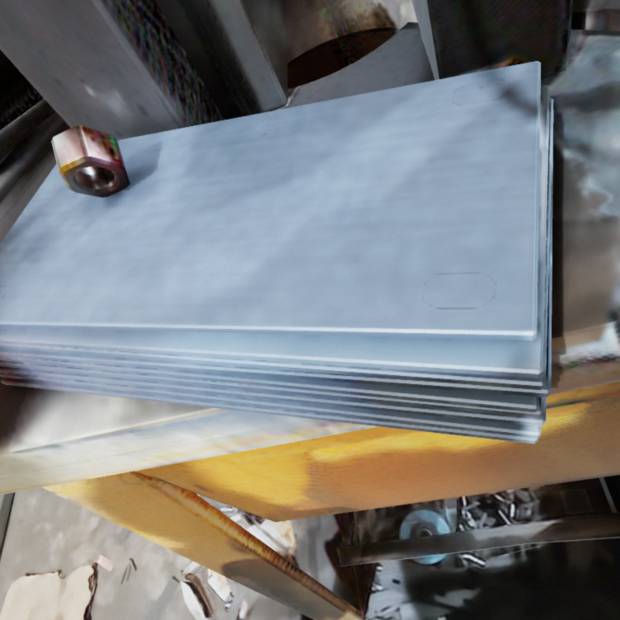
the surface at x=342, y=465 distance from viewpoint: 348 mm.
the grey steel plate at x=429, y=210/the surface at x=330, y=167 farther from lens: The surface at x=330, y=167.
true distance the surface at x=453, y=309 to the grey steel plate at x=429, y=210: 32 mm.
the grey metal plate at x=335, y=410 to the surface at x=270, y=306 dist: 33 mm.
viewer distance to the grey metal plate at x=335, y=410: 124 mm.
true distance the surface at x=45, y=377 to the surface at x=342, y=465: 233 mm.
